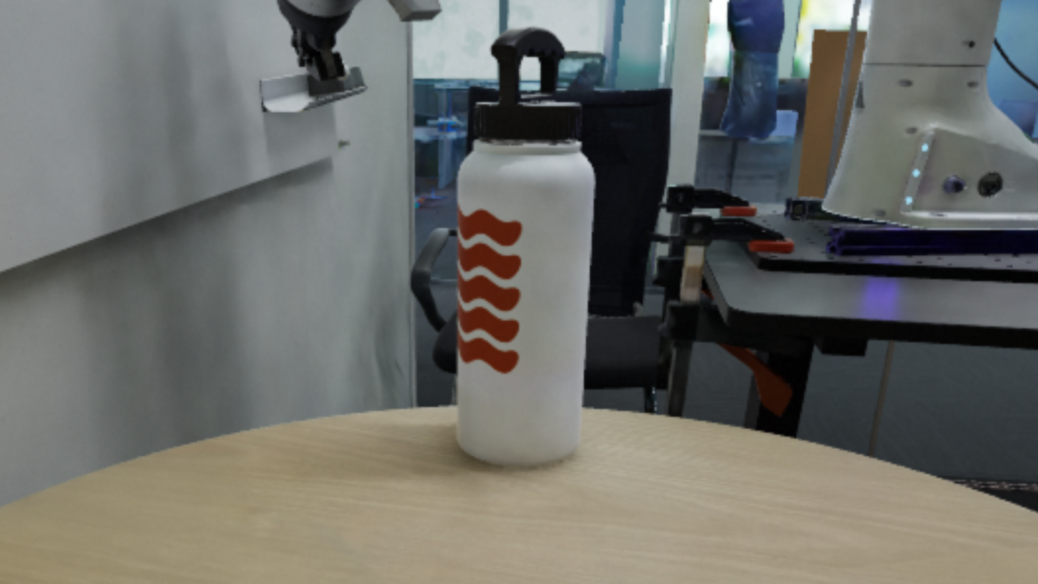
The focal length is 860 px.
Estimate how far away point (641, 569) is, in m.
0.48
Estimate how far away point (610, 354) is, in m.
1.73
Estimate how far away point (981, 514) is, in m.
0.54
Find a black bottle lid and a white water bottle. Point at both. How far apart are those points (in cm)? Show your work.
Black bottle lid: pixel (549, 124), depth ≈ 52.9 cm
White water bottle: pixel (504, 191), depth ≈ 53.3 cm
Offset in the image plane ≈ 4.9 cm
Depth offset = 53.3 - 52.9 = 0.4 cm
Total distance = √(offset in the image plane² + depth offset²) = √(4.9² + 0.4²) = 4.9 cm
